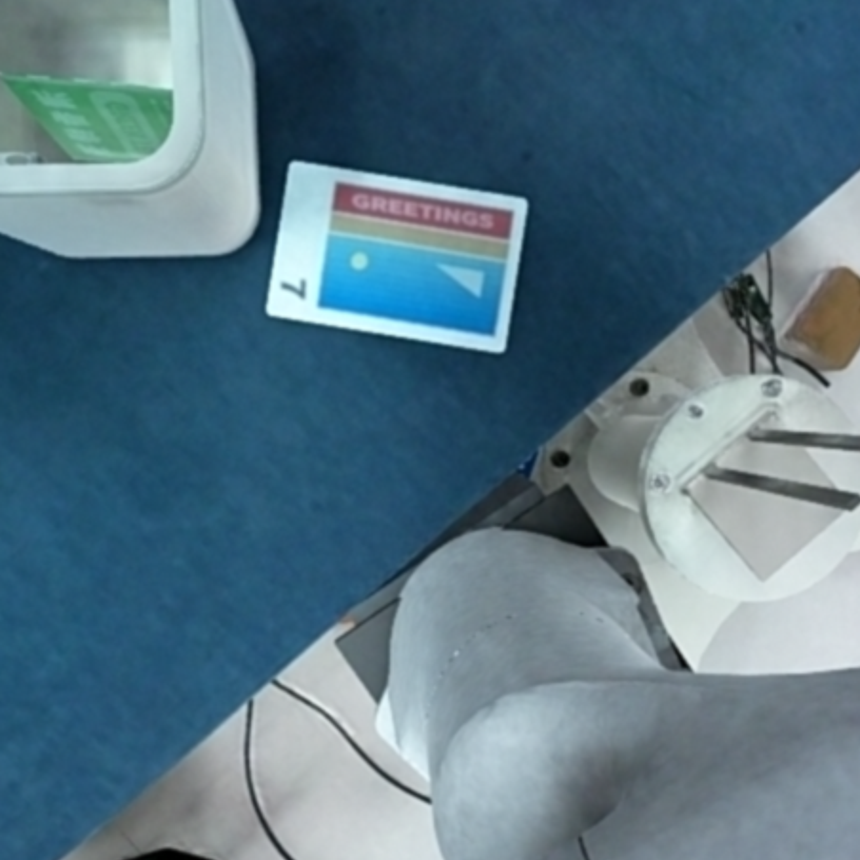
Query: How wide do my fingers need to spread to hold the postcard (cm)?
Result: 9.1 centimeters, roughly.
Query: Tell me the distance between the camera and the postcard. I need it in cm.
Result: The camera is 49.3 centimeters from the postcard.
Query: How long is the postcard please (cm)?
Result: Approximately 14.2 centimeters.
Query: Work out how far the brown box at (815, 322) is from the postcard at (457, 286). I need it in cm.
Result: That's roughly 85.7 centimeters.
